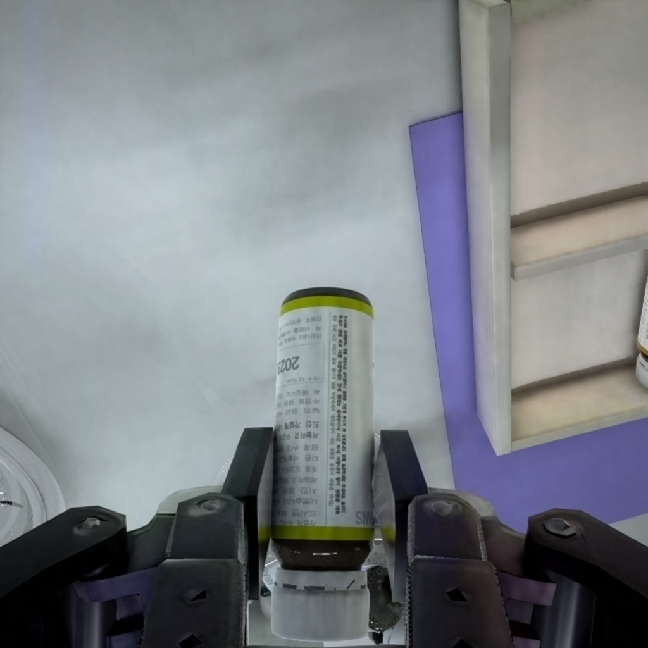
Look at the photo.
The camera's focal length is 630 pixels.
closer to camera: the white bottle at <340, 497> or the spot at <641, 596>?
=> the spot at <641, 596>
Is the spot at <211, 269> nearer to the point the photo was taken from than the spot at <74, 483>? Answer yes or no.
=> yes
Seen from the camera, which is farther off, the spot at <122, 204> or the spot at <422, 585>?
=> the spot at <122, 204>
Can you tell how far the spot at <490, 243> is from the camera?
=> 21.5 cm
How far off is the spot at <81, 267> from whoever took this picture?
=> 22.4 cm
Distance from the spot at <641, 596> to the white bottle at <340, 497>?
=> 6.5 cm
